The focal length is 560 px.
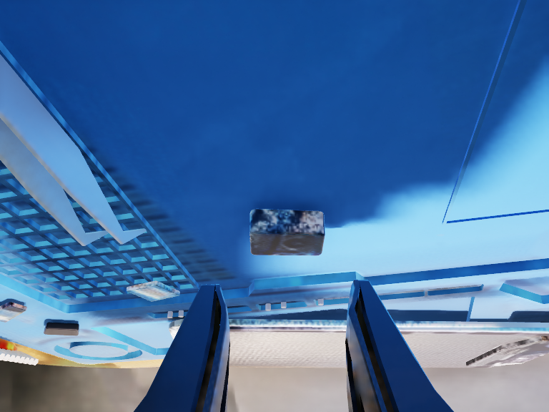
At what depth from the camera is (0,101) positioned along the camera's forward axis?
7.7cm

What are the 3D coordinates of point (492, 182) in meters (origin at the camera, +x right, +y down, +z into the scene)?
(0.046, -0.005, 0.117)

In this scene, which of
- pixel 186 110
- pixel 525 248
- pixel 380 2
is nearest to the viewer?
pixel 380 2

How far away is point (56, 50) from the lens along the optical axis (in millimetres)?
81

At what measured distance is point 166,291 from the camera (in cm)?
16.9

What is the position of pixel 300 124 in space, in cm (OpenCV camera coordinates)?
(0.5, -1.4, 9.8)

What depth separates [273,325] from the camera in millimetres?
195

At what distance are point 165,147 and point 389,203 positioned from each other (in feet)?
0.17

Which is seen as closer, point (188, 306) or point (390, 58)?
point (390, 58)

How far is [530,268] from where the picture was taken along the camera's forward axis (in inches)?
6.19

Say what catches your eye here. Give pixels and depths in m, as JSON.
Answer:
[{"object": "steel tweezers", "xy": [54, 160], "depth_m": 0.091}]

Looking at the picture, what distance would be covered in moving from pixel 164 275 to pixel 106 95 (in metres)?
0.08

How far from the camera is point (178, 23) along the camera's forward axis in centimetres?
7.6

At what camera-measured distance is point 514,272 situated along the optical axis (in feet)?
0.52

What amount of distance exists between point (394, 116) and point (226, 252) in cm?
7.0

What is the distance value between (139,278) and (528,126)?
0.12 m

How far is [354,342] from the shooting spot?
10.3 centimetres
